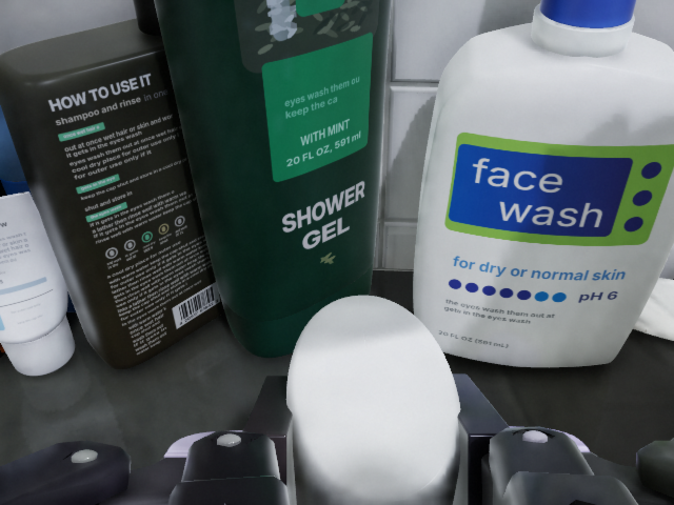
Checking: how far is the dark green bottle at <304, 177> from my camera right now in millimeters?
Around 245 millimetres.
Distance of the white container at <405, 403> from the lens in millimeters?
The white container at <405, 403> sits about 111 millimetres away.
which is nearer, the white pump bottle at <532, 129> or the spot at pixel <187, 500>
The spot at pixel <187, 500>, it seems.
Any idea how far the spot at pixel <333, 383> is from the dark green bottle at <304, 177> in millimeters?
About 140 millimetres, straight-line.
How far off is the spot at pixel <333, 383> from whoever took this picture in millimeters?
I'd estimate 115 millimetres.
